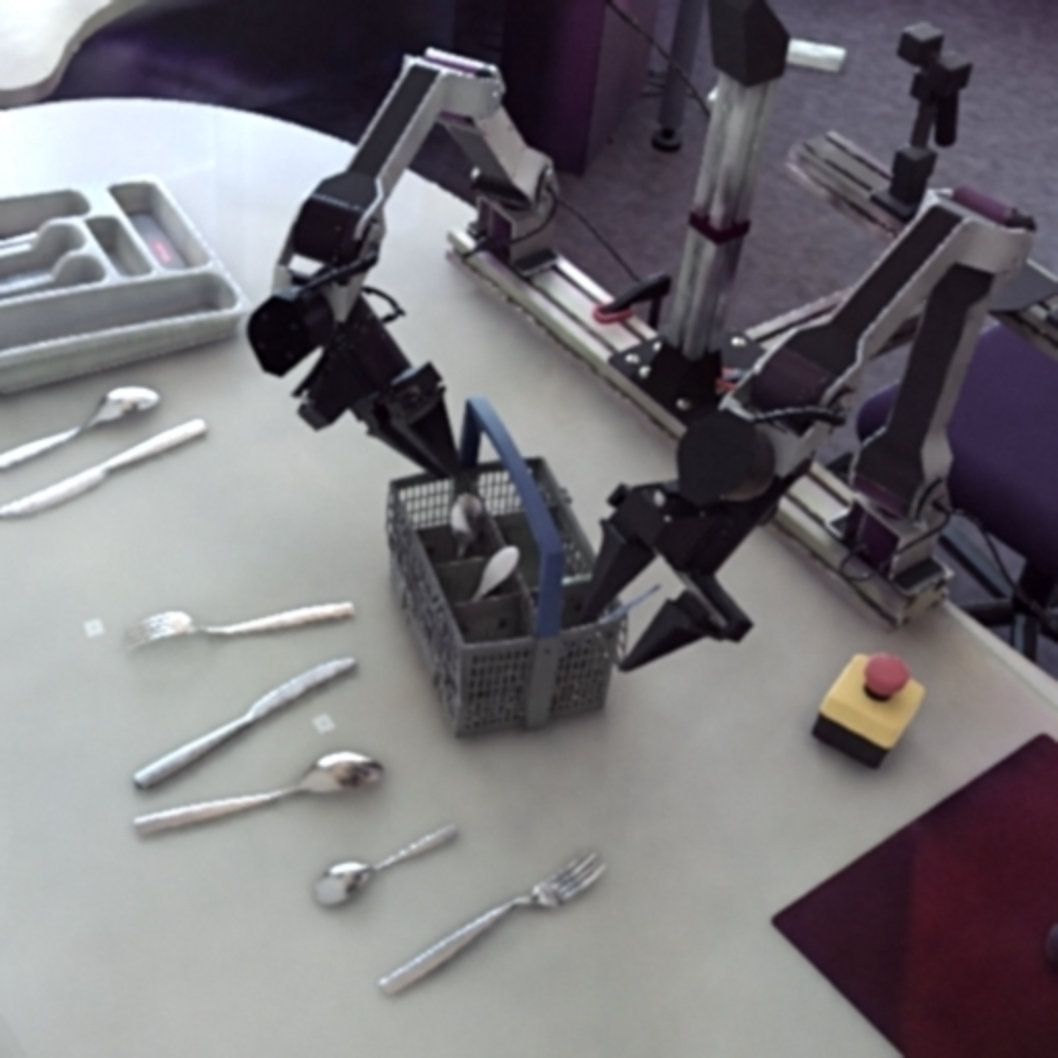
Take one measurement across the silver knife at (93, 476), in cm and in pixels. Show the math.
Physical size: about 22.1 cm
Edge pixels: (7, 516), (204, 425)
Size in the image = sqrt((204 - 7)^2 + (516 - 425)^2) = 217 px
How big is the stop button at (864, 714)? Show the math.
Physical size: about 9.7 cm
Edge pixels: (842, 751), (898, 659)
Size in the image = sqrt((898 - 842)^2 + (751 - 659)^2) = 108 px
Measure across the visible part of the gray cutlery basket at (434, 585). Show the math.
Physical size: about 18.3 cm
Edge pixels: (403, 609), (584, 532)
Size in the image = sqrt((584 - 403)^2 + (609 - 532)^2) = 197 px
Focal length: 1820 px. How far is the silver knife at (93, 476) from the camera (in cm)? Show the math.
Depth = focal length * physical size / size in the image = 1820 * 22.1 / 217 = 185.4 cm
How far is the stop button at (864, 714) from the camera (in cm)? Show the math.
Depth = focal length * physical size / size in the image = 1820 * 9.7 / 108 = 163.5 cm
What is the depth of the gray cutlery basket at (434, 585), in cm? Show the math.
Depth = focal length * physical size / size in the image = 1820 * 18.3 / 197 = 169.1 cm
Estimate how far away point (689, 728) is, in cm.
160.8
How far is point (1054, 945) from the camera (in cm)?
144.9
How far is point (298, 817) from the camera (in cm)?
149.8
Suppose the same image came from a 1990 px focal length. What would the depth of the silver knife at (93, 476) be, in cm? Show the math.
Depth = focal length * physical size / size in the image = 1990 * 22.1 / 217 = 202.7 cm
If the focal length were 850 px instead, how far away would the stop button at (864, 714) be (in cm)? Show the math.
Depth = focal length * physical size / size in the image = 850 * 9.7 / 108 = 76.3 cm
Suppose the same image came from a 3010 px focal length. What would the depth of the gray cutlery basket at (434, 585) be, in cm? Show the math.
Depth = focal length * physical size / size in the image = 3010 * 18.3 / 197 = 279.6 cm
